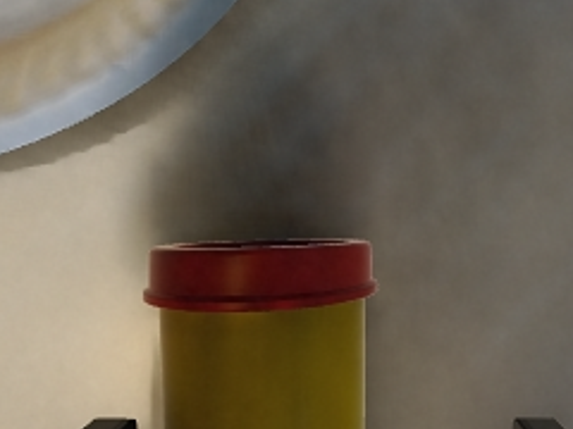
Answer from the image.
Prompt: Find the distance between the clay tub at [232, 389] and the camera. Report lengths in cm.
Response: Approximately 7.7 centimetres.

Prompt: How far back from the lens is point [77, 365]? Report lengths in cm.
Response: Approximately 12.4 centimetres.

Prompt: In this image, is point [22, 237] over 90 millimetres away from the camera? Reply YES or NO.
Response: YES.

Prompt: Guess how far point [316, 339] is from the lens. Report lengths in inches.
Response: Approximately 3.1 inches.

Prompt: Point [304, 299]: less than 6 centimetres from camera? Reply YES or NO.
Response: NO.

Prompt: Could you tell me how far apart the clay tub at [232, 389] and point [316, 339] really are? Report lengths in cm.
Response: Approximately 1.5 centimetres.

